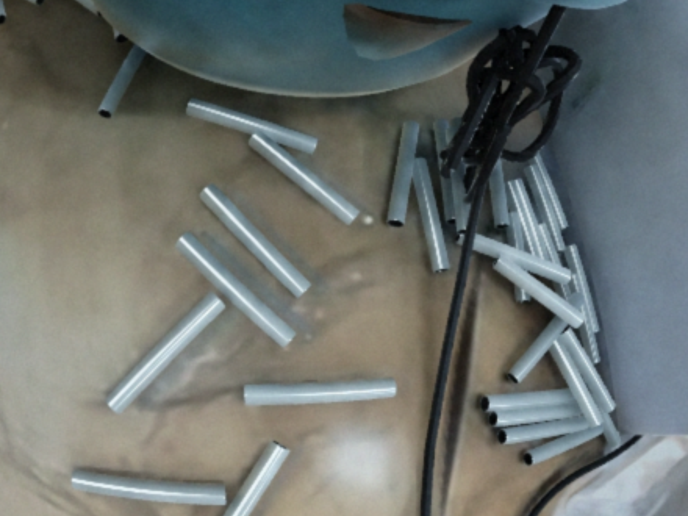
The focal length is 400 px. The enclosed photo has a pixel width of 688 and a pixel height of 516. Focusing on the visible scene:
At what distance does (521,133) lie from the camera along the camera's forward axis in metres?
0.117

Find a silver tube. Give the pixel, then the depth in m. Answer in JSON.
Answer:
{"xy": [268, 130], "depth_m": 0.087}

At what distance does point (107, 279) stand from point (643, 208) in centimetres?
13.4

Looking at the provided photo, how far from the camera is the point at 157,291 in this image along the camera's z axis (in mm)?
74

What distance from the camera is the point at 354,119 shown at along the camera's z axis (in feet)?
0.326

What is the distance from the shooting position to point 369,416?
7.9cm

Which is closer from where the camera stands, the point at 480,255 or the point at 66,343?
the point at 66,343

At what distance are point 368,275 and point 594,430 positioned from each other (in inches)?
3.12

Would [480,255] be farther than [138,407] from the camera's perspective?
Yes

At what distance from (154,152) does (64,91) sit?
0.114 feet

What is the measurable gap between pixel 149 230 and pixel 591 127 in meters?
0.125

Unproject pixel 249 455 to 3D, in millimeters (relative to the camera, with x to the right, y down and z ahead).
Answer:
(-19, 39, 70)

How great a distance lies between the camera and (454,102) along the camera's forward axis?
11.2 centimetres

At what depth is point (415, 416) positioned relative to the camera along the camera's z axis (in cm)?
8.2

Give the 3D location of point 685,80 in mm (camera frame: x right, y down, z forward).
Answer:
(87, -46, 67)

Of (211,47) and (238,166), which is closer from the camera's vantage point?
(211,47)

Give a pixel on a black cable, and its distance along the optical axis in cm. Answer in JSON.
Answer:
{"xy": [499, 119], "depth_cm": 7.1}

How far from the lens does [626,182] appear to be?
9.2cm

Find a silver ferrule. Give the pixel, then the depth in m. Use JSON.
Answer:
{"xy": [524, 194], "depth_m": 0.103}

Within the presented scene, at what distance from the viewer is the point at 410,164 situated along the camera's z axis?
9.4cm
